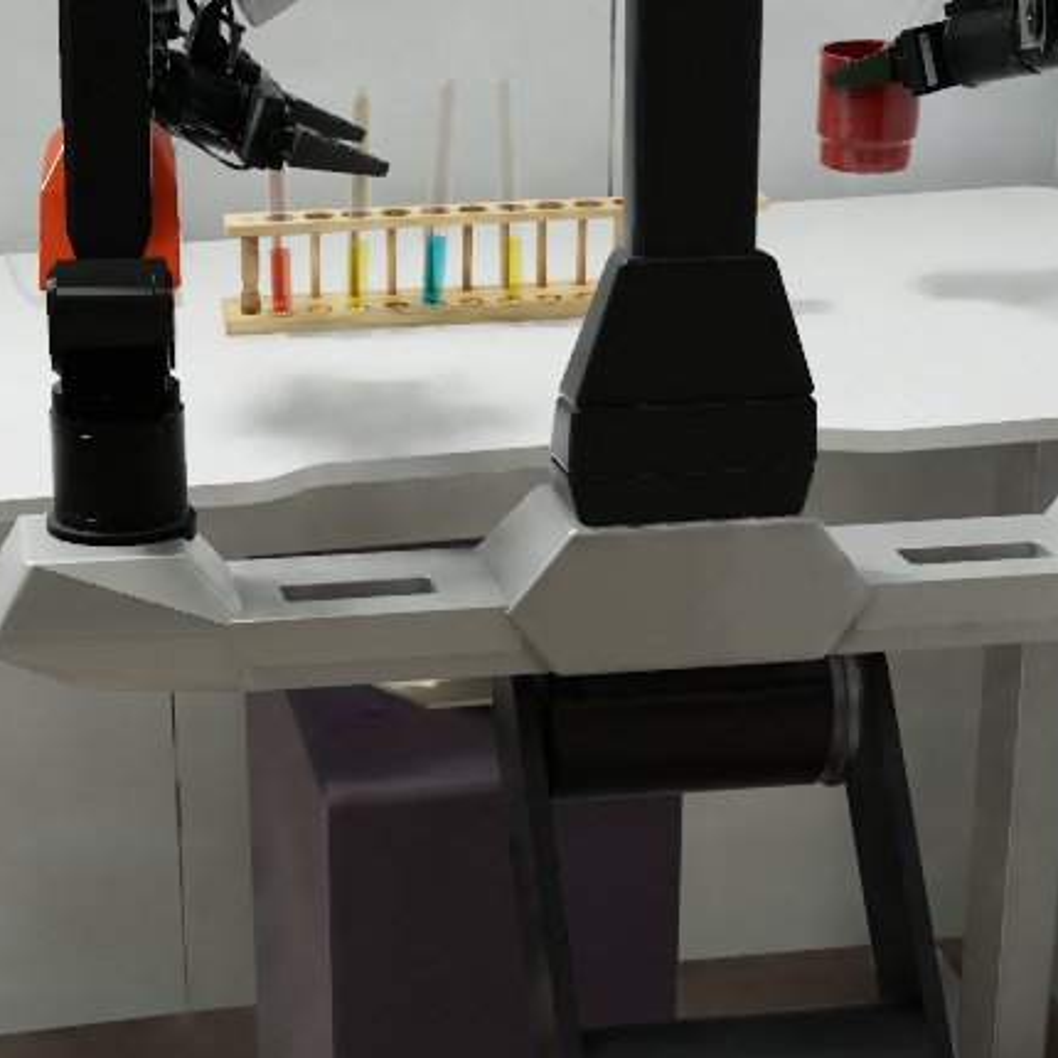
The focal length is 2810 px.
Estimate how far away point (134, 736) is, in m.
2.541
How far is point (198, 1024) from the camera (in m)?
2.645
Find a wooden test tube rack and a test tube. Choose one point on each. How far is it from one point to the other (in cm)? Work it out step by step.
Wooden test tube rack: pixel (554, 298), depth ~ 214.4 cm
Test tube: pixel (451, 109), depth ~ 206.1 cm
Gap across the image ~ 15.5 cm
Depth gap = 214.4 - 206.1 = 8.3 cm
Distance = sqrt(gap across the image**2 + depth gap**2) = sqrt(15.5**2 + 8.3**2) = 17.6 cm
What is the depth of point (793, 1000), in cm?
265.6
